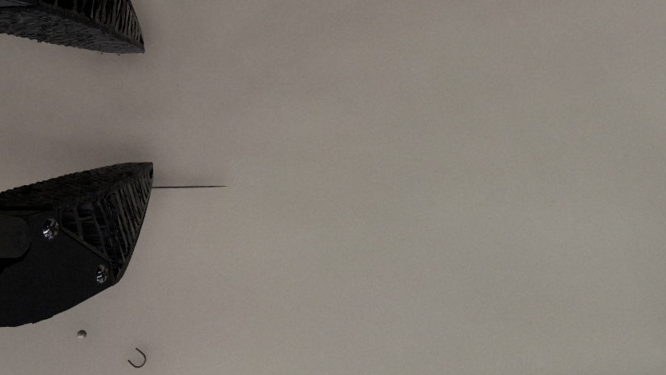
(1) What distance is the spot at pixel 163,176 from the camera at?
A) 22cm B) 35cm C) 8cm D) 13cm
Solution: A
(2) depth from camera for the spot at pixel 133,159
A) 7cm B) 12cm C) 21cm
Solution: C
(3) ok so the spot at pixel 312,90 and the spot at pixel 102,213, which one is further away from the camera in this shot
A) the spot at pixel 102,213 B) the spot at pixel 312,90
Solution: B
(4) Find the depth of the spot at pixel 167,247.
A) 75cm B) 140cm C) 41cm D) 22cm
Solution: D
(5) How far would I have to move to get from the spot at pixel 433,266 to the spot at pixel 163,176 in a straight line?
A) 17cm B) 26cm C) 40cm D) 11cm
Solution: D
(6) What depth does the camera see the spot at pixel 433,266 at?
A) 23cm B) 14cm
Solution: A
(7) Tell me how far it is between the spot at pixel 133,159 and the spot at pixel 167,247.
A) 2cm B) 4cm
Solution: B
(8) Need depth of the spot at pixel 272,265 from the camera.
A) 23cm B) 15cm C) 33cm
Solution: A
